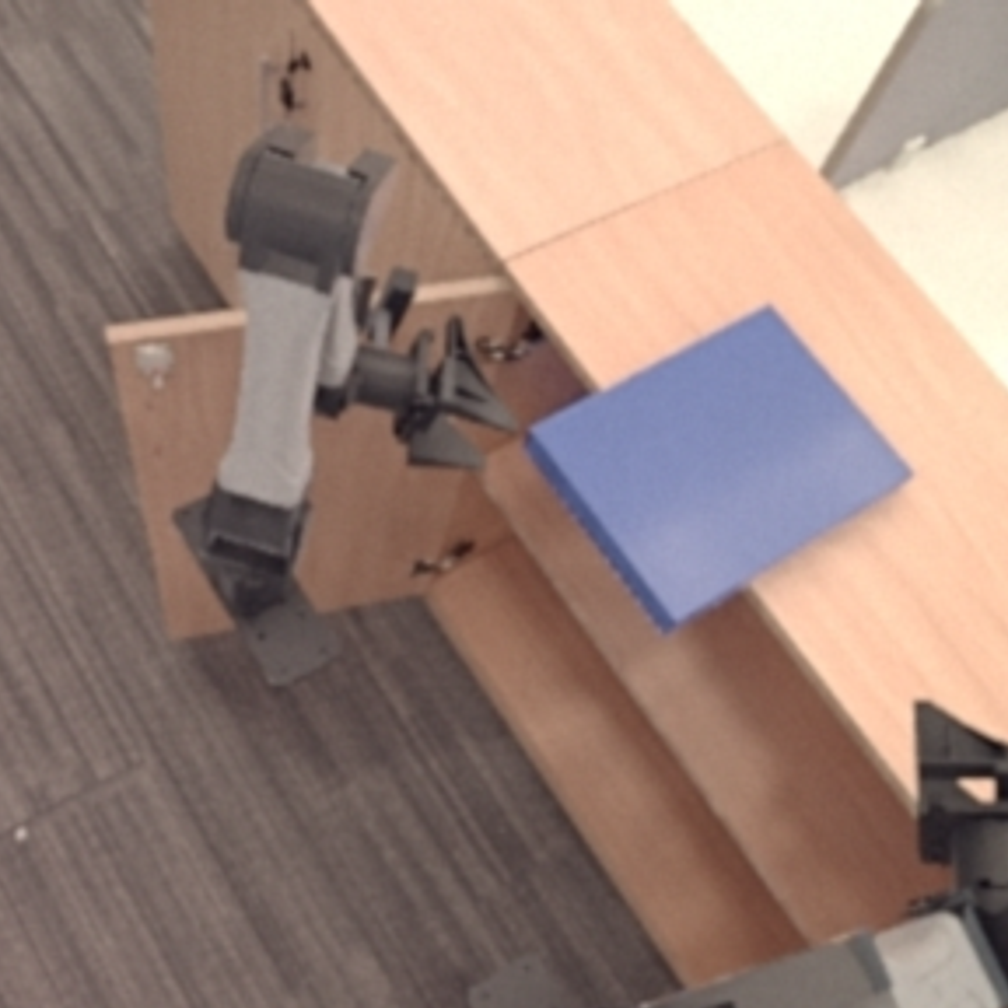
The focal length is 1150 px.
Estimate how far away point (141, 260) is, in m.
2.244
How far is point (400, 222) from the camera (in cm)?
139.3
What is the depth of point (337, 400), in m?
1.001
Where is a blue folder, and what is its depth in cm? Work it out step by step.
Pixel: (726, 460)
Edge pixels: (656, 360), (781, 562)
Size in pixels = sqrt((781 - 656)^2 + (562 - 360)^2) = 238 px
True size ≈ 24.2 cm
Depth = focal length * true size / size in pixels = 1150 * 24.2 / 238 = 116.9 cm
